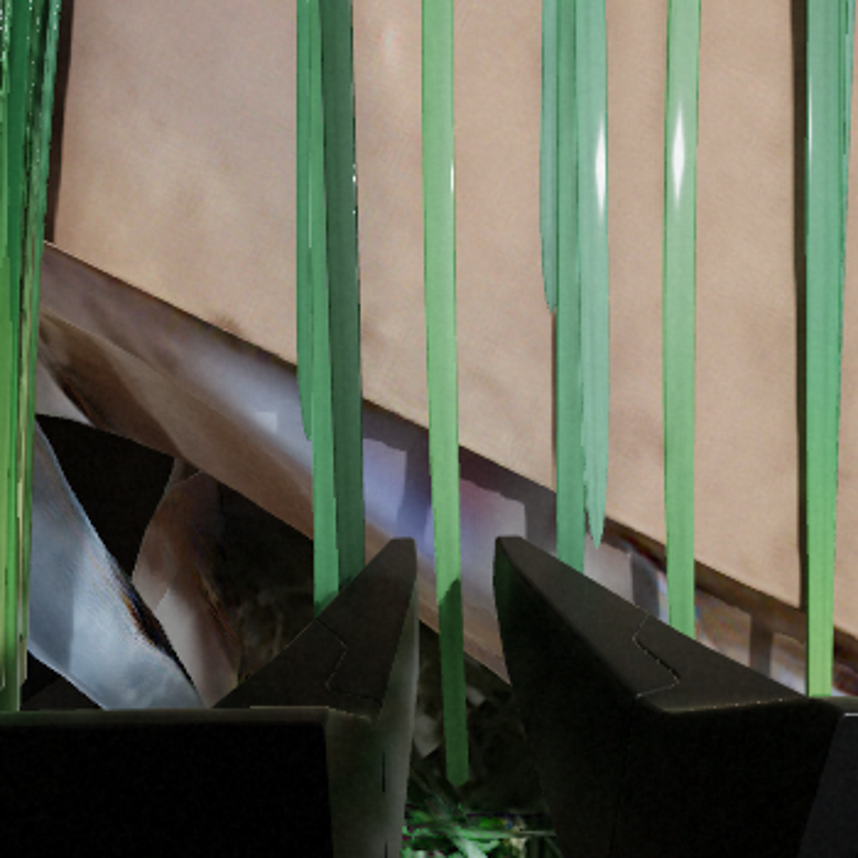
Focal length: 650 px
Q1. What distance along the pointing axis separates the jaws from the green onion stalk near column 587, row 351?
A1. 1.6 cm

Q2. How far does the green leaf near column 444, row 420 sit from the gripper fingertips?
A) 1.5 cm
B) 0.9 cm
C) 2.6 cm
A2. C

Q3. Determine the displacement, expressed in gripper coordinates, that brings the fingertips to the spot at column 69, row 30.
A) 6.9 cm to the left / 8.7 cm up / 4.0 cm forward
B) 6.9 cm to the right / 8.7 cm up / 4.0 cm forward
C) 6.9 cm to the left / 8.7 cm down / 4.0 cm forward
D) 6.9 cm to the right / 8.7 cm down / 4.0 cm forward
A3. A

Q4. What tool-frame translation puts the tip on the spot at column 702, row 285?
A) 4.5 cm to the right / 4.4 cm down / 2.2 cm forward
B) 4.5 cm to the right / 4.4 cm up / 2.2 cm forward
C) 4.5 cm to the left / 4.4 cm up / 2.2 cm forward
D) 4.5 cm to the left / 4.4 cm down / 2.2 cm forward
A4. B

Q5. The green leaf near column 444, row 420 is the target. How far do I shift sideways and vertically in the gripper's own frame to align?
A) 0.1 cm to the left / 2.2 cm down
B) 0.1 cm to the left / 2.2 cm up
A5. B

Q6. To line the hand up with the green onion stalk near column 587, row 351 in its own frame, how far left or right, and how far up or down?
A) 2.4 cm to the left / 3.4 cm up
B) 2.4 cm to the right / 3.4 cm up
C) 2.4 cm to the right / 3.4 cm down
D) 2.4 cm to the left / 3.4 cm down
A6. B

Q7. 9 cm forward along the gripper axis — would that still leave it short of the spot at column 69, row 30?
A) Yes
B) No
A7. B

